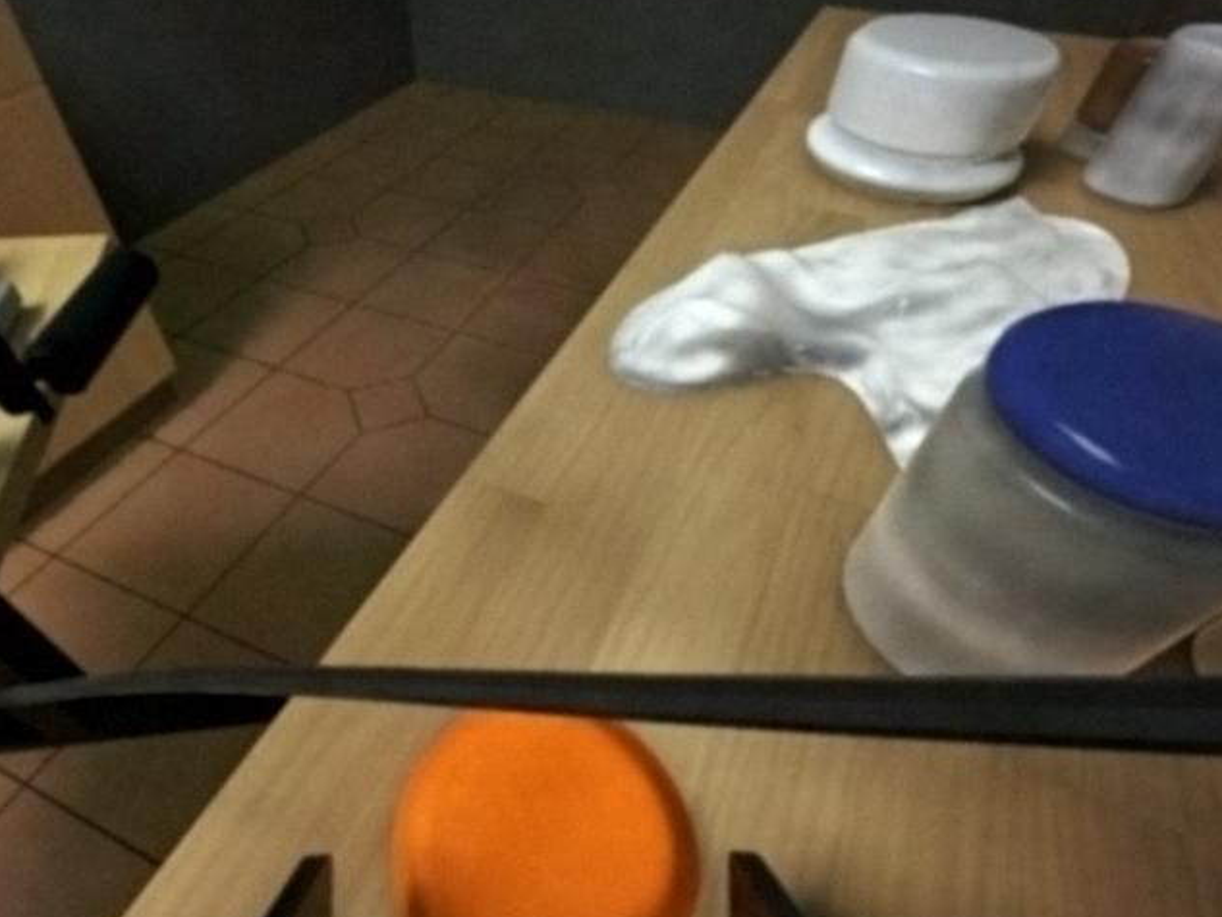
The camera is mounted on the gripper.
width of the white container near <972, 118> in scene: 12.2 cm.
